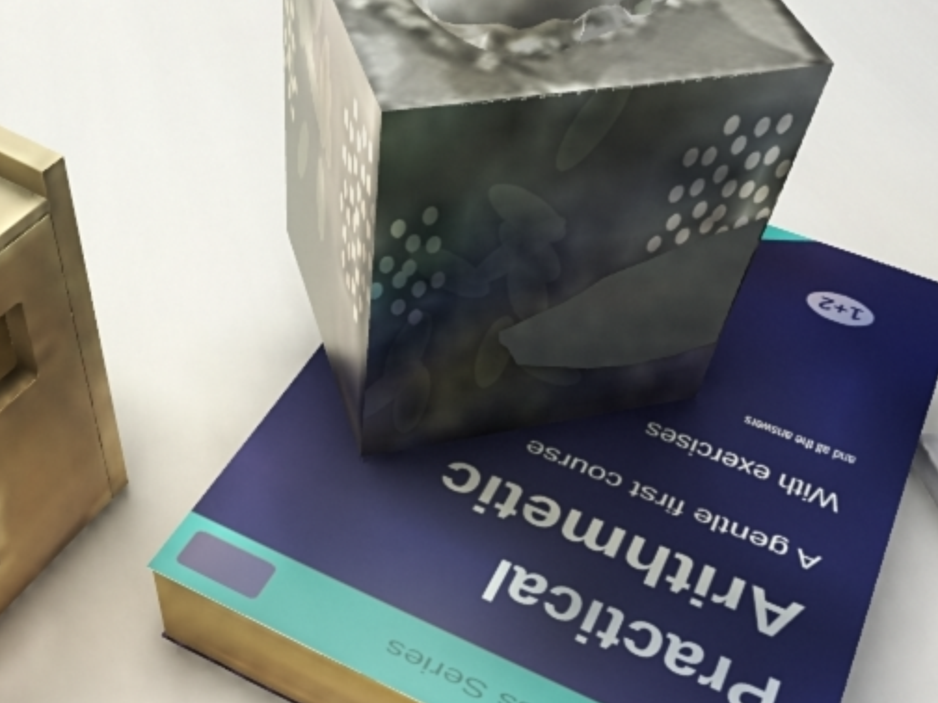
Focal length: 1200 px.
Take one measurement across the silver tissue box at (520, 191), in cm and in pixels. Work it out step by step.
Physical size ~ 15.6 cm
Edges: (287, 195), (783, 187)
Apparent size = sqrt((783 - 287)**2 + (195 - 187)**2) = 496 px
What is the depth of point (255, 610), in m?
0.338
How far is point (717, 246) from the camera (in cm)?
33.7
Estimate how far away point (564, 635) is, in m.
0.336
